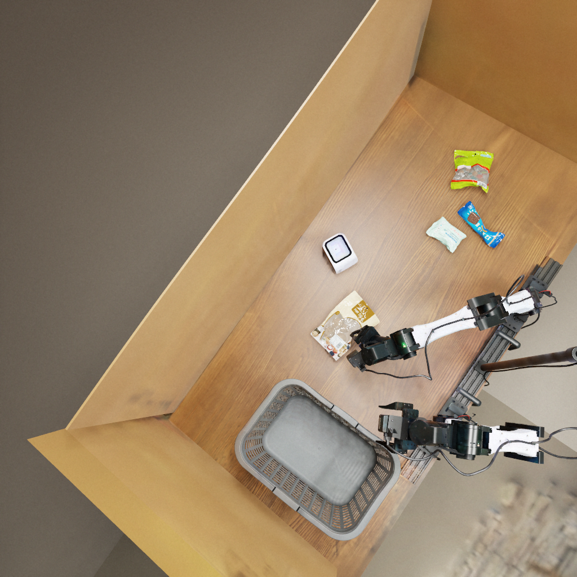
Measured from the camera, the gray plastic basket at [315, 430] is 181 cm away.
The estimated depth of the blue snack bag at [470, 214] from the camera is 190 cm.
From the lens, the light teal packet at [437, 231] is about 191 cm away.
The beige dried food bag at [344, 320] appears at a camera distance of 187 cm.
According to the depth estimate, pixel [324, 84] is 124 cm from the camera.
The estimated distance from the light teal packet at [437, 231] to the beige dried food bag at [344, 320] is 46 cm.
